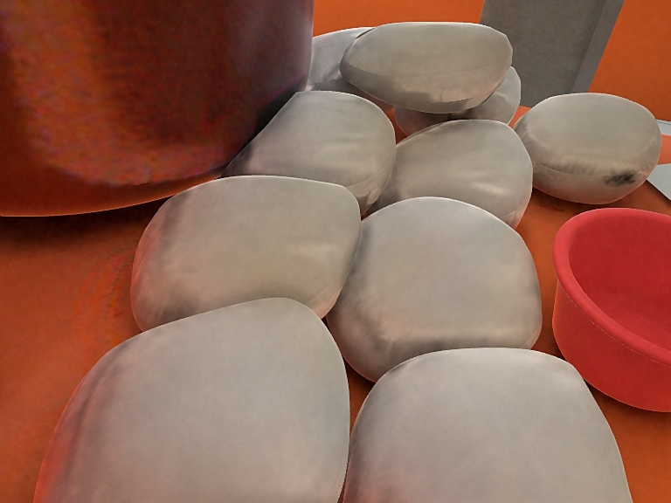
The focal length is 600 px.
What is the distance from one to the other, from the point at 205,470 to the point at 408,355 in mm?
87

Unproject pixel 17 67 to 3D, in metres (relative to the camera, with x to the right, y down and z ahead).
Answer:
(-0.112, -0.065, 0.211)

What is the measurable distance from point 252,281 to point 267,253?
13mm

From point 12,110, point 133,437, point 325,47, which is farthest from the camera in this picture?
point 325,47

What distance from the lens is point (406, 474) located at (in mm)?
169

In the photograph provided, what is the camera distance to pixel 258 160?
28.0 cm

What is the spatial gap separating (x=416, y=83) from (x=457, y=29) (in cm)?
4.1

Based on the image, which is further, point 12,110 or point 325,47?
point 325,47

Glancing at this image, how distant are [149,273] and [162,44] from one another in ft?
0.29

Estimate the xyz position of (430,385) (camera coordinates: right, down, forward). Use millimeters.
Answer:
(30, 42, 187)

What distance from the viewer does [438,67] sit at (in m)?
0.29

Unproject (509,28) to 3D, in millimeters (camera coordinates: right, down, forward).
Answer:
(218, -279, 747)

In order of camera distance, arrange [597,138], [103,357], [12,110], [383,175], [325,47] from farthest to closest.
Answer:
[325,47], [597,138], [383,175], [12,110], [103,357]

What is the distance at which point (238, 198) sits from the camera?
241 mm

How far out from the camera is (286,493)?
6.06 inches

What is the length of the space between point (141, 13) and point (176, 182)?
0.08 meters

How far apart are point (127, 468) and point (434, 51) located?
0.759 ft

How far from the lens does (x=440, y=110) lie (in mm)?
309

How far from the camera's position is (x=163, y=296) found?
0.719 feet

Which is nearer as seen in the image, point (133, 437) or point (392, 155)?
point (133, 437)

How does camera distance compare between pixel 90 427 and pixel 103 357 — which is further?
pixel 103 357

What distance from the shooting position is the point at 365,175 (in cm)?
27.5

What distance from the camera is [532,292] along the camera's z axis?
23.1cm
